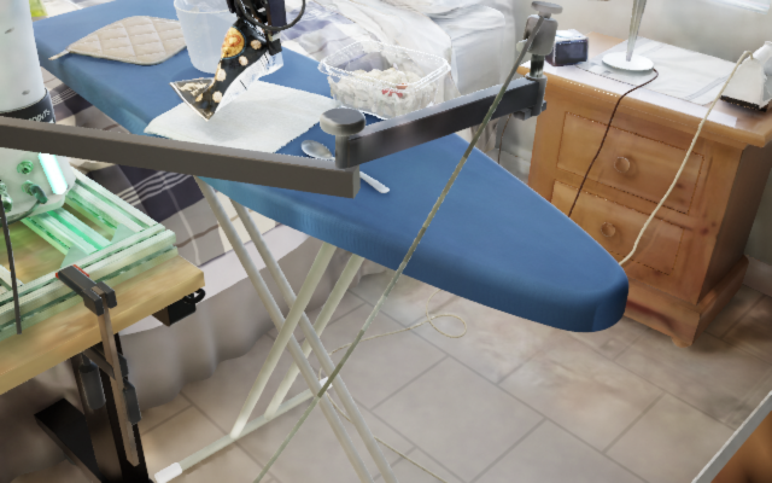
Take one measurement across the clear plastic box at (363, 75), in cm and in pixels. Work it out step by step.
Physical size ≈ 19.3 cm
Edges: (318, 64), (436, 94)
Size in pixels = √((436 - 318)² + (94 - 64)²) = 122 px
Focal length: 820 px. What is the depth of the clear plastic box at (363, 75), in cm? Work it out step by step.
Distance = focal length × physical size / size in pixels = 820 × 19.3 / 122 = 129.7 cm
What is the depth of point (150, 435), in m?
1.94
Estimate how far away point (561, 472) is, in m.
1.86
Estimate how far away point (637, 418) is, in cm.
201.2
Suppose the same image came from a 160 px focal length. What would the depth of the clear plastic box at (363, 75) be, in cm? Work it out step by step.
Distance = focal length × physical size / size in pixels = 160 × 19.3 / 122 = 25.3 cm
